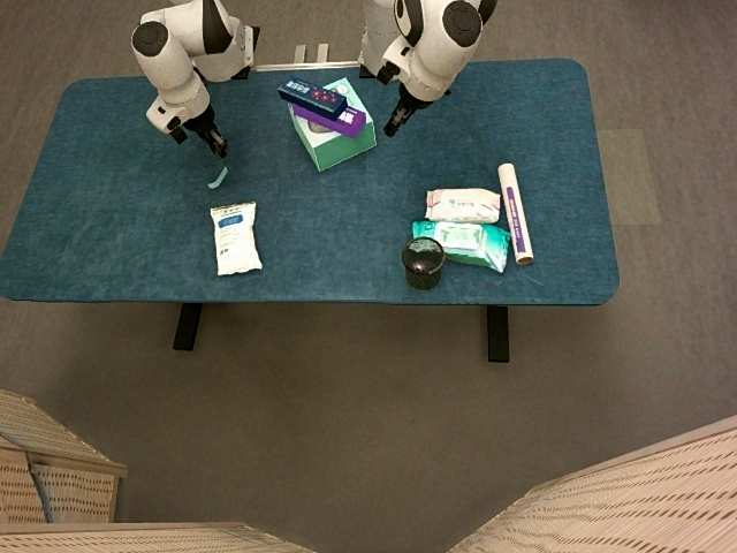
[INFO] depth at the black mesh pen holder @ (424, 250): 1.19 m
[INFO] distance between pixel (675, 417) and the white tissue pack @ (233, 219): 1.50 m
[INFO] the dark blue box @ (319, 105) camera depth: 1.25 m
